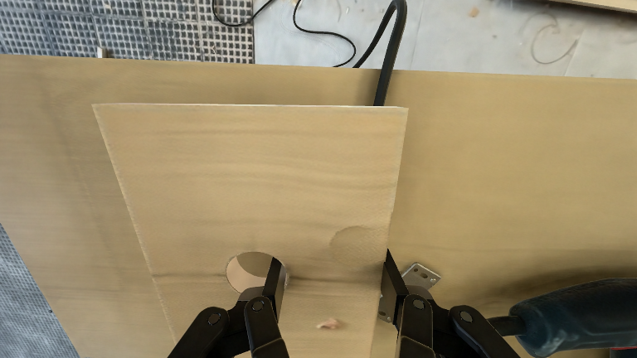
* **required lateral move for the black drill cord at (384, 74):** Right
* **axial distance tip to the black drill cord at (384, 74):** 3.4 cm
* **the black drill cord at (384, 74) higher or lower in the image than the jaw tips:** Higher
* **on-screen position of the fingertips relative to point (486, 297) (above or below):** Above
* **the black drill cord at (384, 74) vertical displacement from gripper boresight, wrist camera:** Up 11.7 cm
